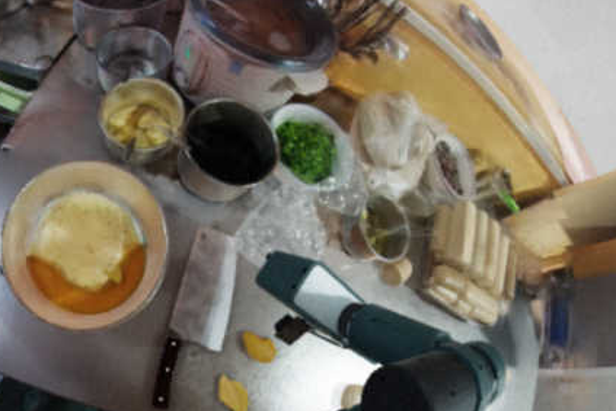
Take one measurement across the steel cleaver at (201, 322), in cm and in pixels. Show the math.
Physical span: about 8.6 cm
Opposite edges: (173, 314), (225, 330)
Span in the image = sqrt((225 - 173)^2 + (330 - 314)^2) = 54 px
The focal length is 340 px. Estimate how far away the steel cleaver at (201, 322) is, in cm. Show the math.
Distance from the camera = focal length * physical span / span in the image = 340 * 8.6 / 54 = 54.1 cm
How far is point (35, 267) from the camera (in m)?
0.395
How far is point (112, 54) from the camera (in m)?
0.522
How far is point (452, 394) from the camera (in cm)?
14.1
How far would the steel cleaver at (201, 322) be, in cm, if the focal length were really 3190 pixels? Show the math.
Distance from the camera = focal length * physical span / span in the image = 3190 * 8.6 / 54 = 508.0 cm
